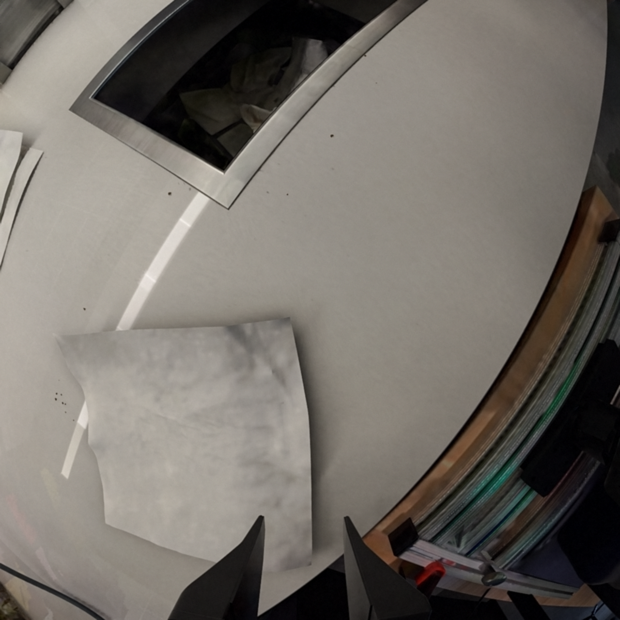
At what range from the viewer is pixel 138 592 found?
0.623 feet

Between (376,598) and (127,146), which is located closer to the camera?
(376,598)

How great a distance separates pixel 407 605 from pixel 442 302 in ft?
0.53

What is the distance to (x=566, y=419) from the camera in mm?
242

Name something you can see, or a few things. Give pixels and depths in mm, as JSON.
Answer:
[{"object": "white paper towel", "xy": [231, 410], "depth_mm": 157}]

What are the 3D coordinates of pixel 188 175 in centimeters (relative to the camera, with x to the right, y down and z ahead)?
(-7.5, -8.3, 16.6)

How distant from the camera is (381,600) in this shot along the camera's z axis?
75 millimetres

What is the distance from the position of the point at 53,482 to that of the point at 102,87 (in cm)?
34.8

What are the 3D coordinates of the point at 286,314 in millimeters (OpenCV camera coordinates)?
(-13, 2, 174)

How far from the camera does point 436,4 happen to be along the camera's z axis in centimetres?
15.9

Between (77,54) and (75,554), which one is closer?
(77,54)

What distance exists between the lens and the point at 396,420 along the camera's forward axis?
18.0 cm

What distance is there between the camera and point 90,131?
0.16 meters

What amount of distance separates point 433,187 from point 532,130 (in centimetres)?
11.9

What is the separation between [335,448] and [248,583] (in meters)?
0.10

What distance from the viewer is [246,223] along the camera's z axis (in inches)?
6.72

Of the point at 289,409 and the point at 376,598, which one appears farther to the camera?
the point at 289,409

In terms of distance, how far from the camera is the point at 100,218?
168 millimetres
